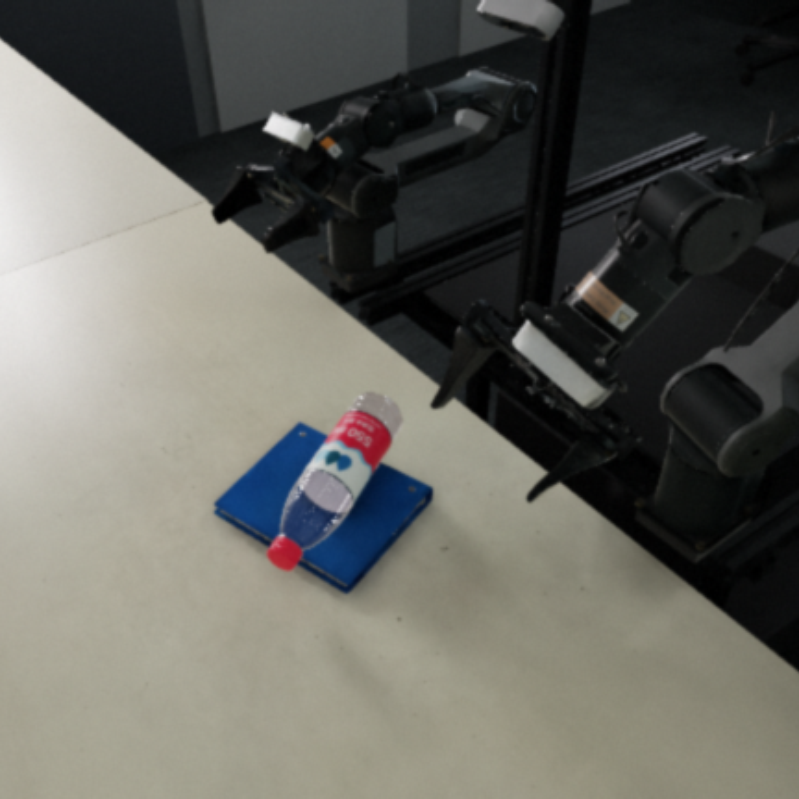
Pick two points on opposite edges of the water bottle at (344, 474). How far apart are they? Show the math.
Physical span ≈ 6.1 cm
Endpoints: (315, 455), (364, 487)
Apparent span = √((364 - 315)² + (487 - 455)²) = 59 px
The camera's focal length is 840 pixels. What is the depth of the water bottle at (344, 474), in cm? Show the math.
Distance = focal length · physical span / apparent span = 840 · 6.1 / 59 = 86.8 cm
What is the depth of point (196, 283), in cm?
129.1
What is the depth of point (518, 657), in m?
0.776
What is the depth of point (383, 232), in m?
1.177
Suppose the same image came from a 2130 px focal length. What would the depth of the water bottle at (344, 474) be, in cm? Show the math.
Distance = focal length · physical span / apparent span = 2130 · 6.1 / 59 = 220.2 cm
